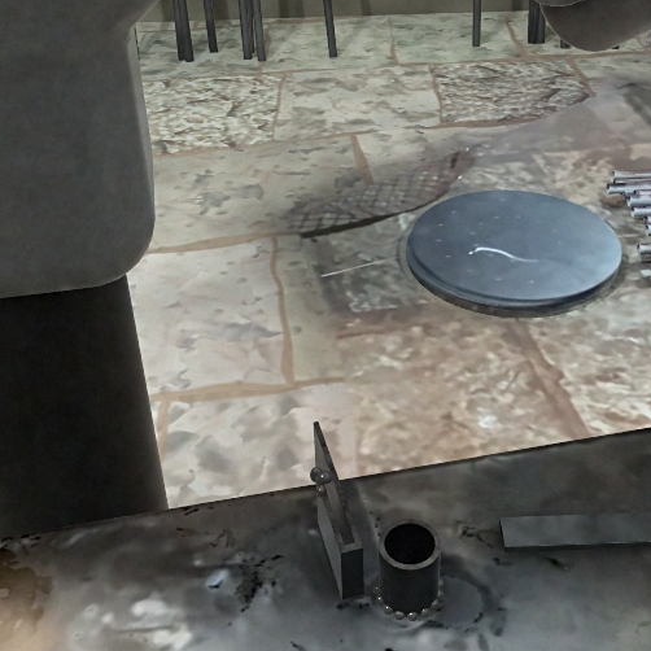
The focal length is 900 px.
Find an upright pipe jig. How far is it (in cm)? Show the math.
Position in the image: (416, 553)
Edge pixels: (408, 519), (408, 618)
Apparent size = 618 - 519 = 99 px
Actual size ≈ 4.8 cm
Depth = focal length × actual size / apparent size = 900 × 4.8 / 99 = 43.6 cm
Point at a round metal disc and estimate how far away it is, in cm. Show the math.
Position in the image: (466, 262)
Edge pixels: (406, 254), (622, 254)
Apparent size = 622 - 406 = 216 px
Actual size ≈ 51.5 cm
Depth = focal length × actual size / apparent size = 900 × 51.5 / 216 = 214.6 cm
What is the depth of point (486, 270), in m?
2.072
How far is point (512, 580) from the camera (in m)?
0.466
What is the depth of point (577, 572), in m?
0.470
